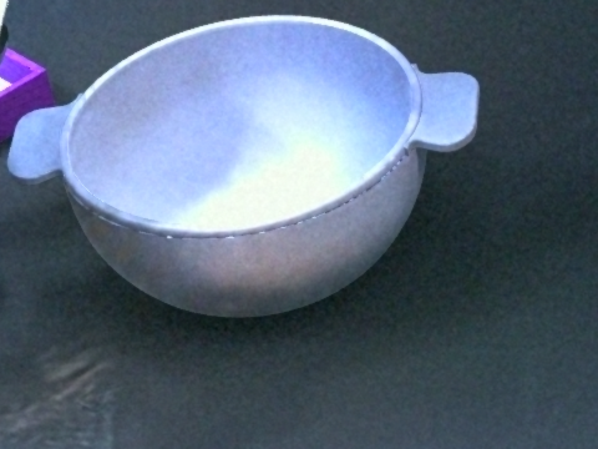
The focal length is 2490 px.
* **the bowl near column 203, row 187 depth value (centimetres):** 86.4
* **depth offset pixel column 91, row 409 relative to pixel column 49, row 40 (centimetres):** -18.1
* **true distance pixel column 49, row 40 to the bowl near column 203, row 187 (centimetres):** 13.8
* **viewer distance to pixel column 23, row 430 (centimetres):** 78.7
